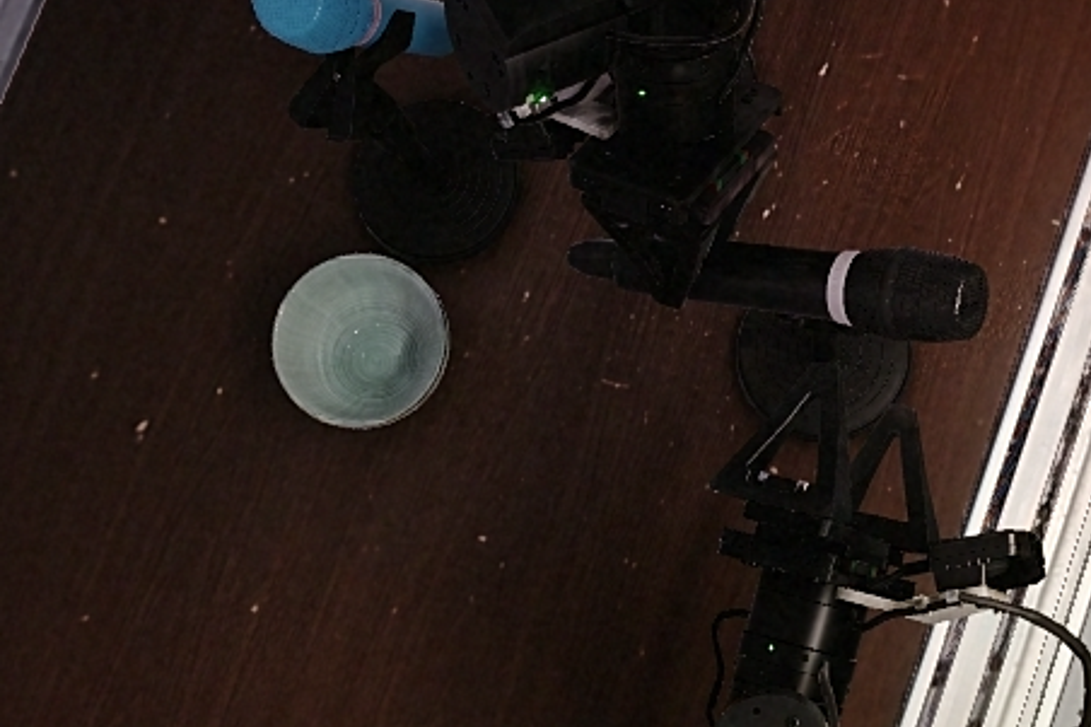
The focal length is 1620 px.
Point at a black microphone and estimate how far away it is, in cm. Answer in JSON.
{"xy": [918, 305], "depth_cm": 75.4}
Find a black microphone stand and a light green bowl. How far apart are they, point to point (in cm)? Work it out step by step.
Black microphone stand: pixel (442, 206), depth ≈ 105.8 cm
Light green bowl: pixel (372, 315), depth ≈ 105.5 cm
Difference across the image ≈ 8.4 cm
Depth difference = 105.8 - 105.5 = 0.3 cm
Straight-line distance = √(difference across the image² + depth difference²) = √(8.4² + 0.3²) = 8.4 cm
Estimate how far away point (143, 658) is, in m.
1.040
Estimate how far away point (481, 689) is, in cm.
103.1
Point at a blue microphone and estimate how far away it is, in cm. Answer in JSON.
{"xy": [317, 3], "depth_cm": 76.2}
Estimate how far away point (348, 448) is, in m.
1.056
